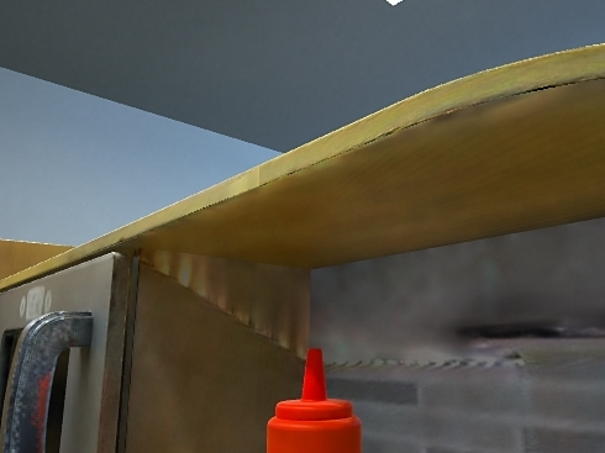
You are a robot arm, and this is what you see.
How far does the microwave door near (x=61, y=363) lie from the point of view of this shot, in millimetres?
The camera is 344 mm from the microwave door near (x=61, y=363).
Please identify which of the spot at pixel (x=337, y=405) and the spot at pixel (x=246, y=336) is nearest the camera.
The spot at pixel (x=337, y=405) is in front.
Range to the spot at pixel (x=432, y=411), in millimetres?
The depth is 264 mm.
Is the gap between the camera and the spot at pixel (x=453, y=337) smaller than 500 mm?
yes
What's the distance to the spot at pixel (x=562, y=338) from the camera position, in millimetres?
218 mm.
Looking at this photo, is the spot at pixel (x=394, y=357) farther from the camera than the spot at pixel (x=9, y=361)?
no
